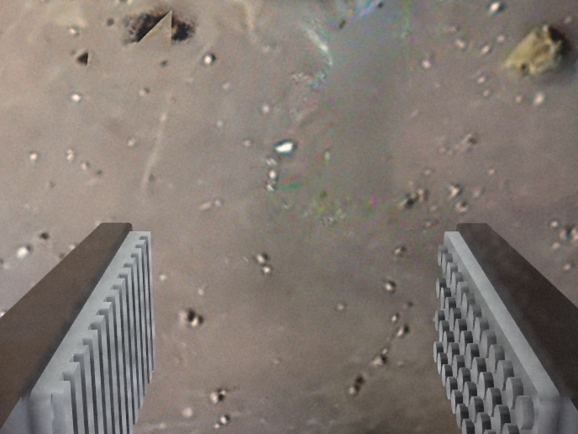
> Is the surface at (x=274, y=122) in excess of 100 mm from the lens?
Yep
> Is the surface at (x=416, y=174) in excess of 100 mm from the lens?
Yep
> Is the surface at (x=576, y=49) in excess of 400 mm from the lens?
Nope
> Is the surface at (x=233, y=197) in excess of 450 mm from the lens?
Nope
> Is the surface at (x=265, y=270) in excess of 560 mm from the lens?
Nope
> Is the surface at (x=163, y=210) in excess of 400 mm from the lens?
Nope
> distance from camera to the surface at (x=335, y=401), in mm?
The estimated depth of the surface at (x=335, y=401) from the camera is 256 mm.
